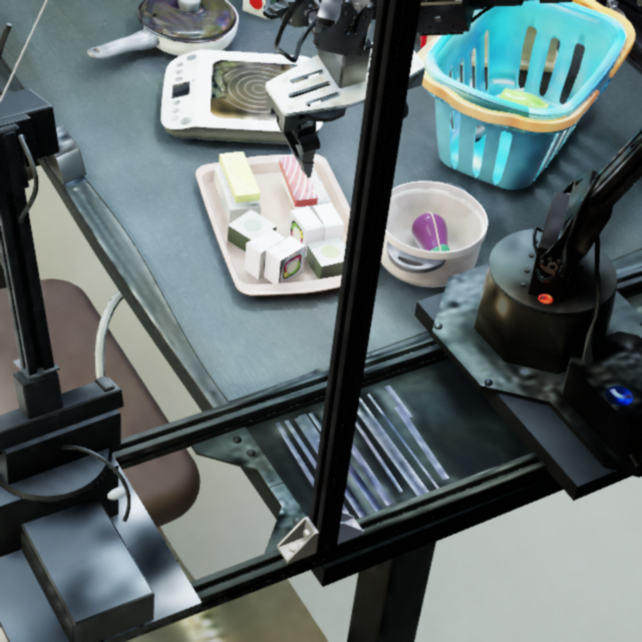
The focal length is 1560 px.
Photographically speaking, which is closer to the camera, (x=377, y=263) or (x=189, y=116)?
(x=377, y=263)

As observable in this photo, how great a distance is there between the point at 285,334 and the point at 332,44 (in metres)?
0.319

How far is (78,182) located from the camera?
1.705m

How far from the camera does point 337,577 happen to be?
1371 mm

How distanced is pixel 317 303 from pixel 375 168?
1.797 feet

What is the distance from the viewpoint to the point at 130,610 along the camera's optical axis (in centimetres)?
123.8

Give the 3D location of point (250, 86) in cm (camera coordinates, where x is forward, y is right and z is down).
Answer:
(180.4, -8.2, -27.1)

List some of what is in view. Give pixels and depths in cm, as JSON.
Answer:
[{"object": "blue basket", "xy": [607, 39], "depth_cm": 179.8}, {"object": "pale pink tray", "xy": [240, 276], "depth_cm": 161.2}, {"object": "toy eggplant", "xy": [433, 239], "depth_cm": 163.2}, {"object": "yellow block", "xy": [243, 192], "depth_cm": 166.0}]

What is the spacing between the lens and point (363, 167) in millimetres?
1073

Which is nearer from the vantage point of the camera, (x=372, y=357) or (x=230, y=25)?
(x=372, y=357)

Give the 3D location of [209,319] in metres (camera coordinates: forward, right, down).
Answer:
(1.565, -0.112, -0.002)

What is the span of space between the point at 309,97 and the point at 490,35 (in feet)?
1.613

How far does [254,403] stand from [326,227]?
245 mm

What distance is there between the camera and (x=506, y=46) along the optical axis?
1.870 metres

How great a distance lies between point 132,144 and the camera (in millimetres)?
1762

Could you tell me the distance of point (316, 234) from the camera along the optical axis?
162.5 centimetres

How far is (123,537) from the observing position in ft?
4.338

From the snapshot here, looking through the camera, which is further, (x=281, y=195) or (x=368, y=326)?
(x=281, y=195)
